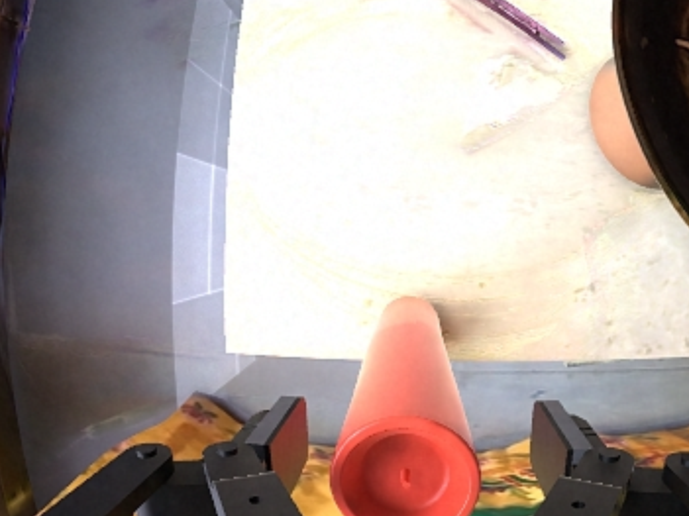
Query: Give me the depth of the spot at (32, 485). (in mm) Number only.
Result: 940
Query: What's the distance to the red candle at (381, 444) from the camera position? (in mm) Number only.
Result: 123
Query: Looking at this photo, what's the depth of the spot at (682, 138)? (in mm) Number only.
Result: 160
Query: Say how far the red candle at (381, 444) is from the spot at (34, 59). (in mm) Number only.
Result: 1133
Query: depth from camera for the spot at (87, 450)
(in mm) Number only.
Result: 908
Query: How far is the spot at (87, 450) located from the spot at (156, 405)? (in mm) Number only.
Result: 224
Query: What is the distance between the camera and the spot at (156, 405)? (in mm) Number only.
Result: 877
